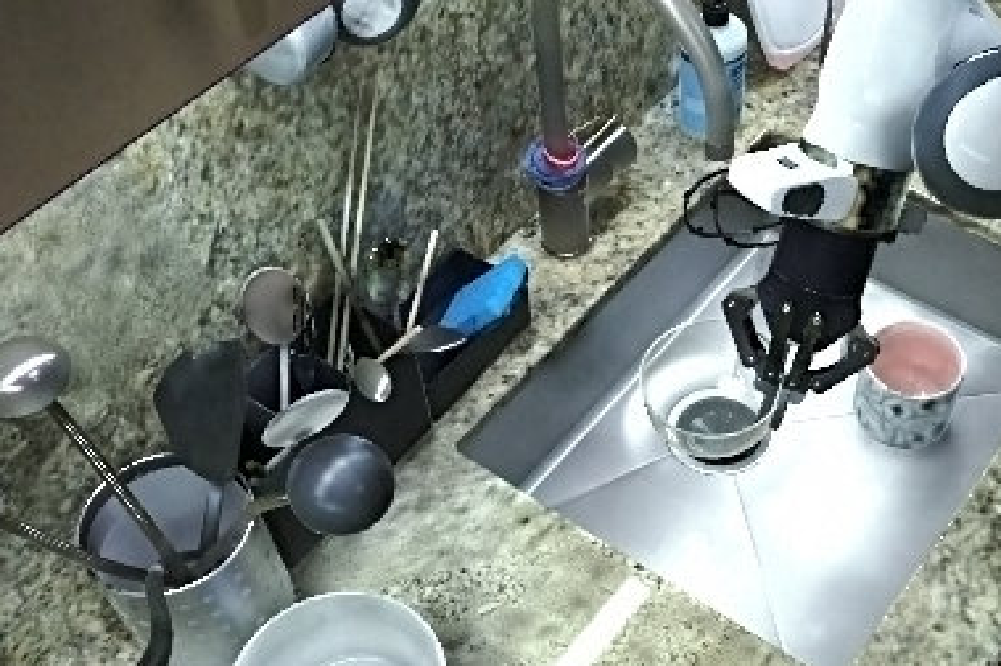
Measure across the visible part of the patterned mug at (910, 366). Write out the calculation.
Actual size ≈ 13.0 cm
Opposite edges: (902, 448), (916, 320)
Apparent size = √((916 − 902)² + (448 − 320)²) = 129 px
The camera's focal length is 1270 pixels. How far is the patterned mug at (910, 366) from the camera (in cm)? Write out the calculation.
Distance = focal length × actual size ÷ apparent size = 1270 × 13.0 ÷ 129 = 128.0 cm
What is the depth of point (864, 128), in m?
0.877
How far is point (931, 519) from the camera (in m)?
1.239
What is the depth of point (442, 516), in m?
1.057
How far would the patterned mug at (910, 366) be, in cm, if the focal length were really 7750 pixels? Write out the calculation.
Distance = focal length × actual size ÷ apparent size = 7750 × 13.0 ÷ 129 = 781.0 cm
